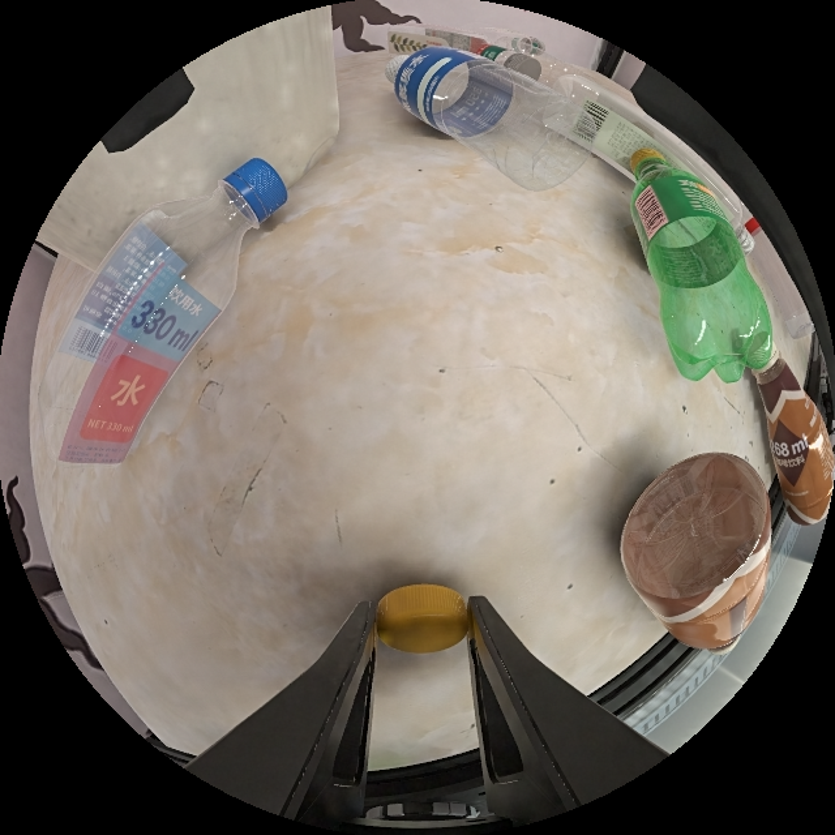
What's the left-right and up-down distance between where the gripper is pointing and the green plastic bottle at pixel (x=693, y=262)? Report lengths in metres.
right 0.114 meters and up 0.129 meters

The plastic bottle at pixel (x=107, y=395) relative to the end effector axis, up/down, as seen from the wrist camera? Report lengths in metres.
up 0.075 meters

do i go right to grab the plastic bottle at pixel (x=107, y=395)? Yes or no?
no

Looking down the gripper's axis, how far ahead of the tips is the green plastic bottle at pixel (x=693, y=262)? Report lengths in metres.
approximately 0.025 meters

